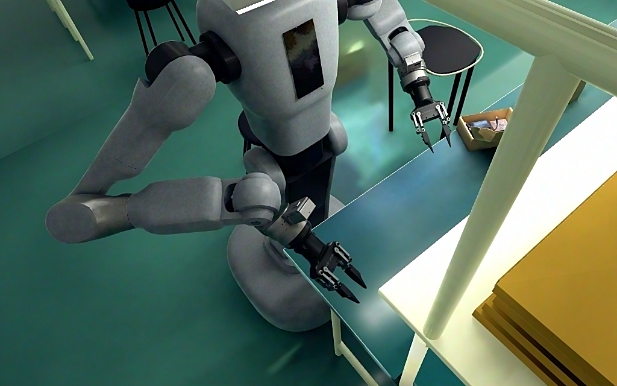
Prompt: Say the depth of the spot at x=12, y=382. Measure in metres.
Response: 1.72 metres

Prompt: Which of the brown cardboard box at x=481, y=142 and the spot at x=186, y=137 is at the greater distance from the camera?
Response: The spot at x=186, y=137

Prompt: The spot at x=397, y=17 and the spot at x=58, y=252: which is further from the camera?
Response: The spot at x=58, y=252

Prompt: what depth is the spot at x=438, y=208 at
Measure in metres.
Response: 1.17 metres

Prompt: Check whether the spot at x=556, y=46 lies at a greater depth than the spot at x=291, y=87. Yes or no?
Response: No

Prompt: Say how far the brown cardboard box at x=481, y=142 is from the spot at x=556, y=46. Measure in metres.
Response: 1.11 metres

